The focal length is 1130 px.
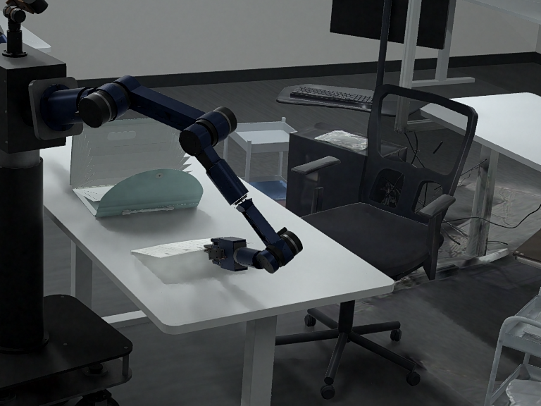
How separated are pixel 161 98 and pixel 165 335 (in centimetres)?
170.1

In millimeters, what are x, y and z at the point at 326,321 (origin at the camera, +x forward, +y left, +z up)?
(4420, -220, -463)

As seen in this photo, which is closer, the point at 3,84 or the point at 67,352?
the point at 3,84

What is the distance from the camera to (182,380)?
4.125 metres

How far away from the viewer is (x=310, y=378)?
4205 mm

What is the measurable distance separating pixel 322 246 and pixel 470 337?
1.486 m

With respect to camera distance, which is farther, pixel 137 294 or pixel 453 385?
pixel 453 385

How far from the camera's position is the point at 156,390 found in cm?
404.6

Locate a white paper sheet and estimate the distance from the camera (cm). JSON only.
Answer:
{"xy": [170, 249], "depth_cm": 315.2}

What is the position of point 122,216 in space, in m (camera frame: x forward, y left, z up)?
(3.468, 0.454, -0.042)

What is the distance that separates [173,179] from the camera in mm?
3426

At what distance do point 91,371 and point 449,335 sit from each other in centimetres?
168.1

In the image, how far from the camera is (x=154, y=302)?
292.0 centimetres

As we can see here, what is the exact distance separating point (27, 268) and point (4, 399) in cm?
39.4

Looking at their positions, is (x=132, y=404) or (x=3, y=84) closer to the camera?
(x=3, y=84)

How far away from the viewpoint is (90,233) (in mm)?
3325

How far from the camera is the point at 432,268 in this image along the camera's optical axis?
4.092m

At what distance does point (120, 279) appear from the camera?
303.9 cm
